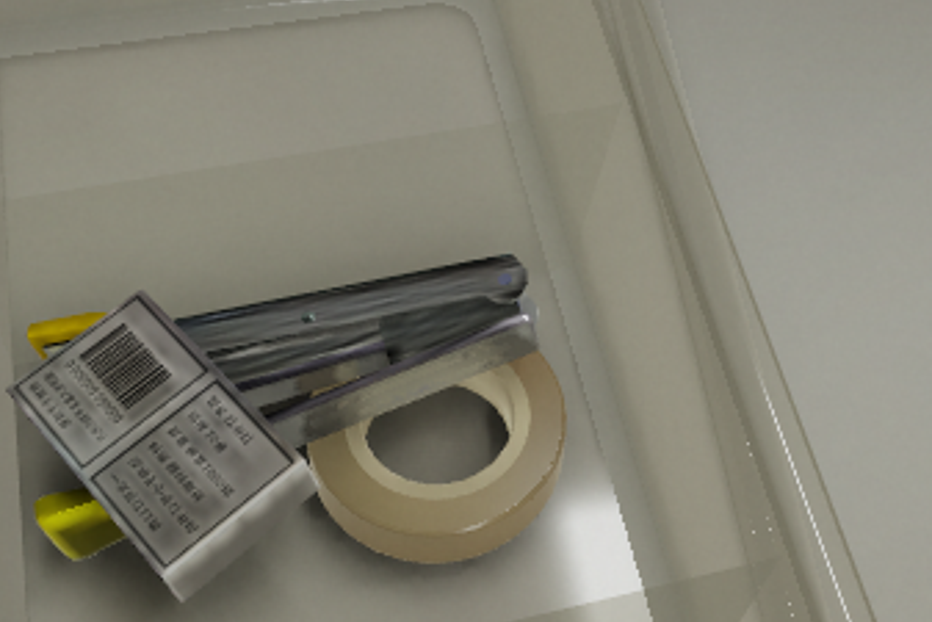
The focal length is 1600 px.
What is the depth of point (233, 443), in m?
0.269
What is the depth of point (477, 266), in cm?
29.9
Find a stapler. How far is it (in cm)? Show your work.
Pixel: (410, 355)
Endpoints: (350, 284), (376, 414)
Apparent span = √((376 - 350)² + (414 - 284)²) = 133 px
Actual span ≈ 2.5 cm
Distance from the camera = focal length · actual span / apparent span = 1600 · 2.5 / 133 = 30.1 cm
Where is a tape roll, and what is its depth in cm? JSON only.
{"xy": [488, 501], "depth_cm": 29.1}
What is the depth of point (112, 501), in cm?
26.4
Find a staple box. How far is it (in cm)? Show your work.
Pixel: (230, 482)
Endpoints: (94, 495), (232, 382)
Apparent span = √((232 - 94)² + (495 - 382)²) = 178 px
Actual span ≈ 2.9 cm
Distance from the camera = focal length · actual span / apparent span = 1600 · 2.9 / 178 = 26.1 cm
